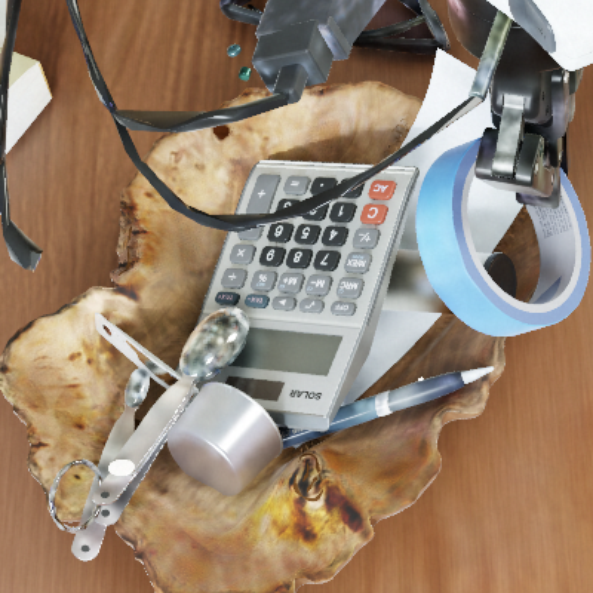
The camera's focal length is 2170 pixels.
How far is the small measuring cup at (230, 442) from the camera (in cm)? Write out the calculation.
Physical span ≈ 4.8 cm
Opposite edges: (182, 414), (268, 464)
Span in pixels = sqrt((268 - 182)^2 + (464 - 414)^2) = 99 px
Distance from the camera = focal length * physical span / span in pixels = 2170 * 4.8 / 99 = 105.2 cm
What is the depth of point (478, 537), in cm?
106.9
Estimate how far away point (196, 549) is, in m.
1.033
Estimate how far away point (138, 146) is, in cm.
122.6
